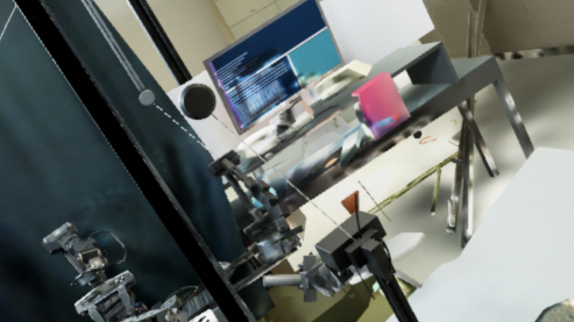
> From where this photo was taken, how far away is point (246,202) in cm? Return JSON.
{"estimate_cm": 169}
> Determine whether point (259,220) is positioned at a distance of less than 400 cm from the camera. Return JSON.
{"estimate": true}
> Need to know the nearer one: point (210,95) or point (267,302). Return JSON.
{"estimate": "point (210,95)"}
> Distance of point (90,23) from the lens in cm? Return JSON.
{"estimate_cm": 163}
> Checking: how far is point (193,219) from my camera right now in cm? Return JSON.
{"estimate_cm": 182}
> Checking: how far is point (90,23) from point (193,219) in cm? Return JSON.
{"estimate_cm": 75}
